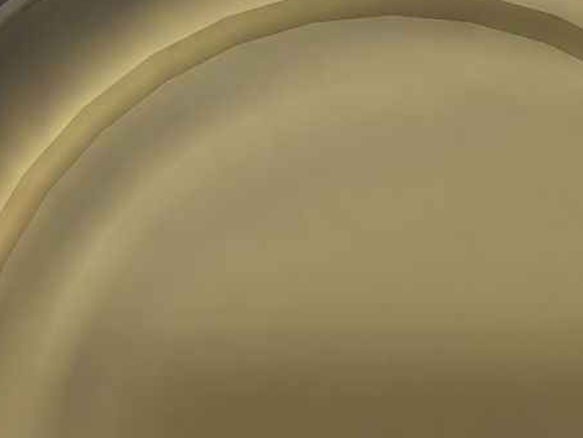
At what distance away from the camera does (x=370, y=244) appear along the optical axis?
0.200ft

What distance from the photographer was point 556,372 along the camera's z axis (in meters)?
0.061

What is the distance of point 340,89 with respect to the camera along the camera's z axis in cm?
6.1

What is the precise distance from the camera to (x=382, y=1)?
61mm

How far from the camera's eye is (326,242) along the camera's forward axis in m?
0.061

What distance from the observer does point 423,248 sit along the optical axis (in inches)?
2.40

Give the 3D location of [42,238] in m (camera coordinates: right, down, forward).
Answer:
(-0.009, 0.001, 0.061)

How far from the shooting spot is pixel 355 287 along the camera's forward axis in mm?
61

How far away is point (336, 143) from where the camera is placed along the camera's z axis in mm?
61

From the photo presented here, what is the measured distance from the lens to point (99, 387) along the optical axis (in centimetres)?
6.1

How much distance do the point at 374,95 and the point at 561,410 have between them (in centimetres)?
1.4

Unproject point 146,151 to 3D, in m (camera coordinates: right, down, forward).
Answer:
(-0.006, -0.003, 0.061)

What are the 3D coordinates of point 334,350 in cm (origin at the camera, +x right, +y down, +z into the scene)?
(0.2, 0.5, 6.1)
